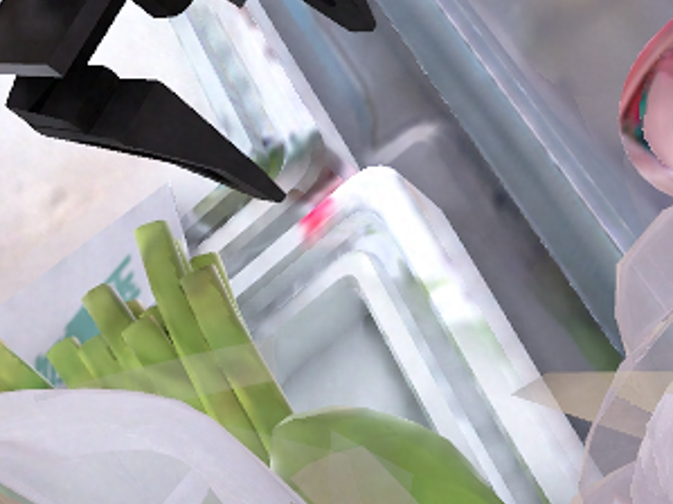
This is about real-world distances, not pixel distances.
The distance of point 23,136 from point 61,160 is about 1.6 in.
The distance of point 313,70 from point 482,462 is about 10.0 in.
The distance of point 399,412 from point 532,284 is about 3.0 in.
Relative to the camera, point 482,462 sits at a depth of 19.3 in.
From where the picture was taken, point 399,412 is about 21.5 in away.
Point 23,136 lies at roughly 29.5 in from the camera.
